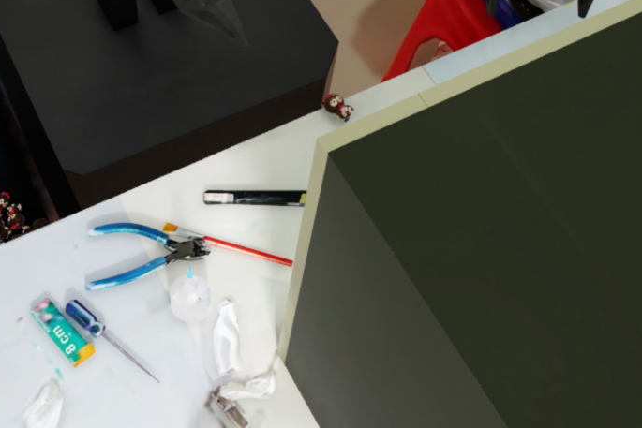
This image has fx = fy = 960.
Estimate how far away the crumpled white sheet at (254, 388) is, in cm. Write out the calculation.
Actual span ≈ 5.4 cm
Edges: (224, 397), (274, 383)
Apparent span = √((274 − 224)² + (397 − 383)²) = 52 px
Distance = focal length × actual span / apparent span = 960 × 5.4 / 52 = 99.7 cm
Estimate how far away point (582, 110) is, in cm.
64.4
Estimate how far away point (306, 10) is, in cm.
185.1
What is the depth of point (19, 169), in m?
1.418
